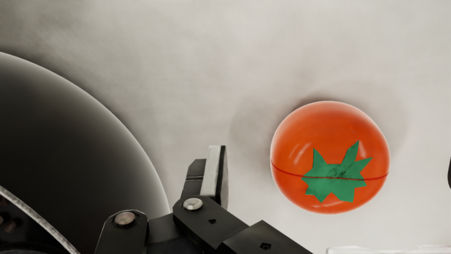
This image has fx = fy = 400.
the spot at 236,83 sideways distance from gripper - left 4.0 centimeters
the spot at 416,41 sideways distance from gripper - right 5.1 centimeters
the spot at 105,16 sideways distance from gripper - left 10.9 centimeters
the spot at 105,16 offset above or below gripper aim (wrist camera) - up 4.3 centimeters
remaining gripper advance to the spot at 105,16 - 6.0 centimeters
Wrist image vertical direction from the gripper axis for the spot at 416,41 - up
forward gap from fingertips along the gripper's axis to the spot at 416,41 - 5.7 centimeters
